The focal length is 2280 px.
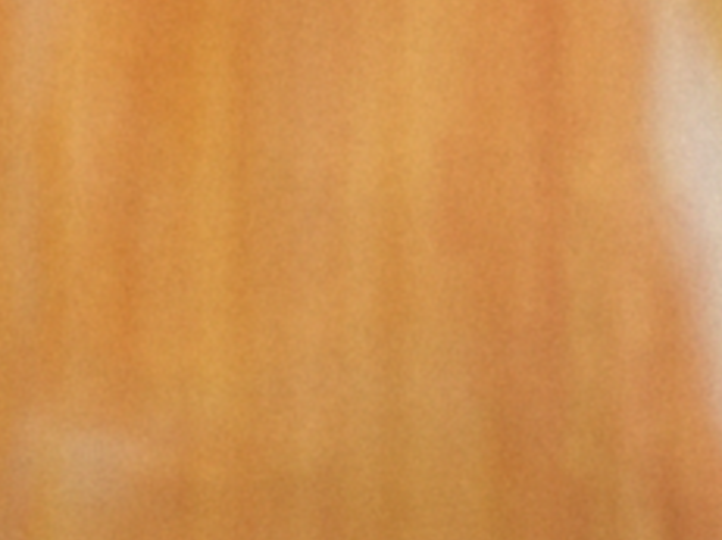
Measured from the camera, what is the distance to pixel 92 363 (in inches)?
2.86

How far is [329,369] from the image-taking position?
7.3 cm

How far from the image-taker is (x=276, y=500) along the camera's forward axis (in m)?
0.072

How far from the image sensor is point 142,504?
0.072 meters

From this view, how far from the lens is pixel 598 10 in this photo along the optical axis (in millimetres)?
76

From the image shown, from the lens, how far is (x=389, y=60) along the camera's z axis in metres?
0.076

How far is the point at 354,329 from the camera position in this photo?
7.4 centimetres

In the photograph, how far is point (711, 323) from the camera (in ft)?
0.243

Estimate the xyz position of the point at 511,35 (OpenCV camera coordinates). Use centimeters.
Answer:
(0.5, -0.8, 7.6)

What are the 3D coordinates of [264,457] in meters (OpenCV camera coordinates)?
(-0.003, 0.006, 0.073)

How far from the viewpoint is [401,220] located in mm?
75
